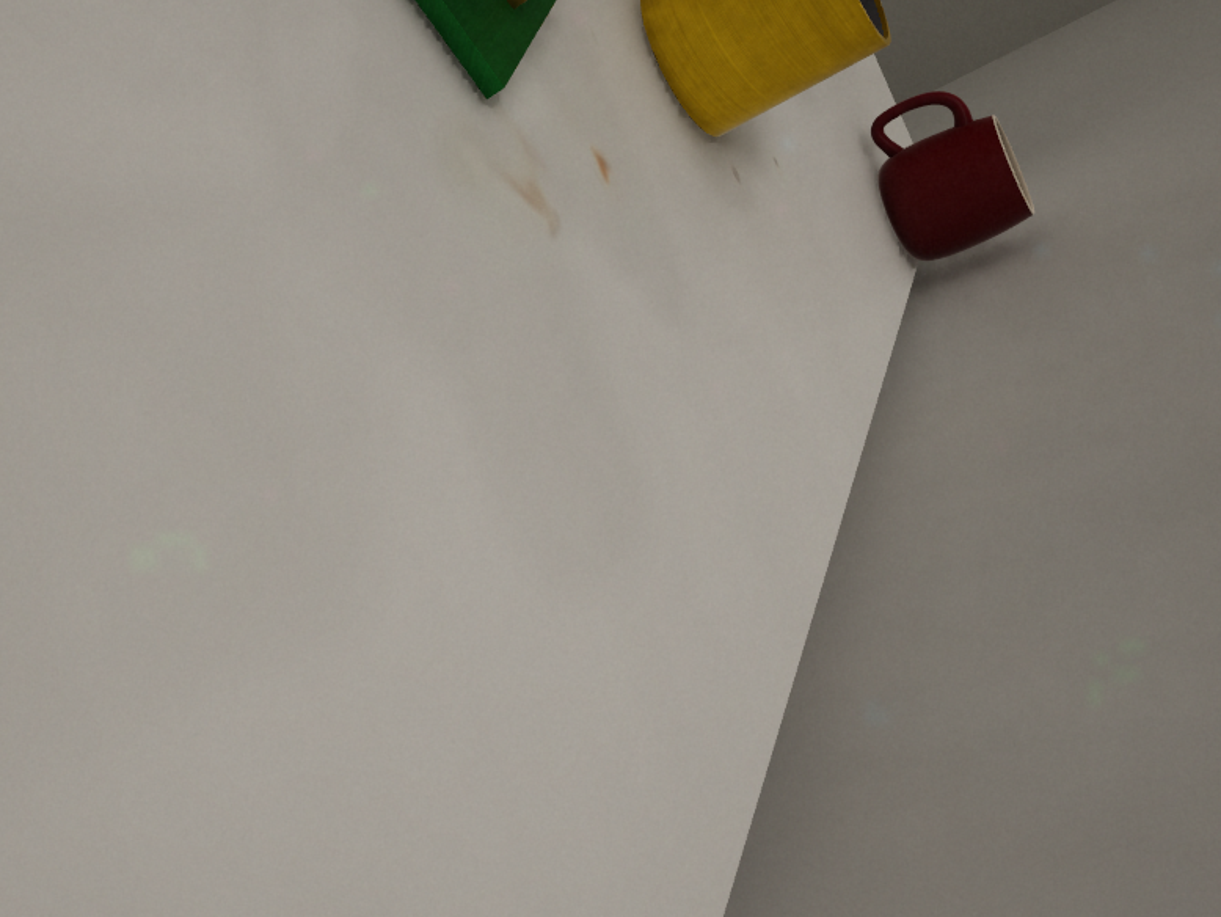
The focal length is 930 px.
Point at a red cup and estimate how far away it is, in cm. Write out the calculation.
Position in the image: (973, 200)
Opposite edges: (915, 95), (975, 246)
Span in pixels = √((975 - 915)² + (246 - 95)²) = 162 px
Physical span ≈ 12.0 cm
Depth = focal length · physical span / span in pixels = 930 · 12.0 / 162 = 68.9 cm
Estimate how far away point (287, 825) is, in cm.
15.0
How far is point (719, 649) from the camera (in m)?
0.283
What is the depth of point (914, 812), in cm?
24.9
